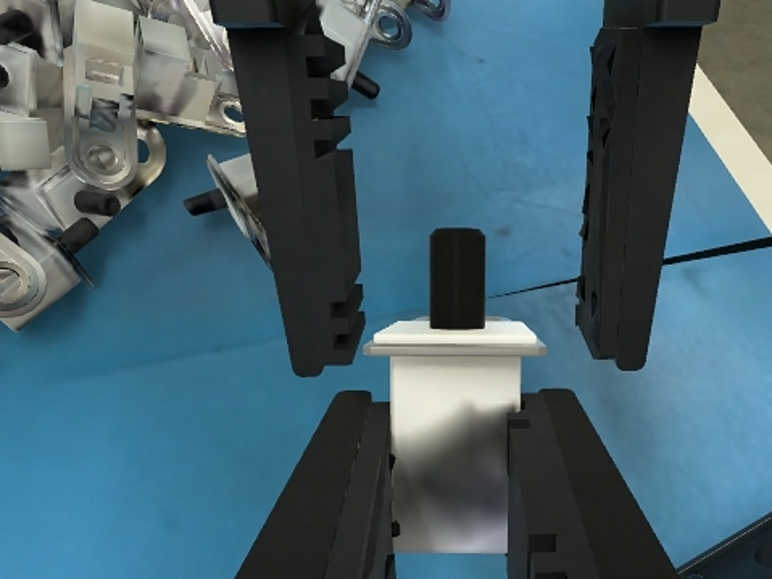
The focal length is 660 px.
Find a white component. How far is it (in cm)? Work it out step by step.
Position in the image: (450, 426)
Edges: (454, 227), (454, 553)
Apparent size = 553 − 227 = 326 px
Real size ≈ 3.2 cm
Distance from the camera = focal length × real size / apparent size = 660 × 3.2 / 326 = 6.5 cm
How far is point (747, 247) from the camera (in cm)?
18.2
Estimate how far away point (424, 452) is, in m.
0.07
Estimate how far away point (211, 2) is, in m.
0.06
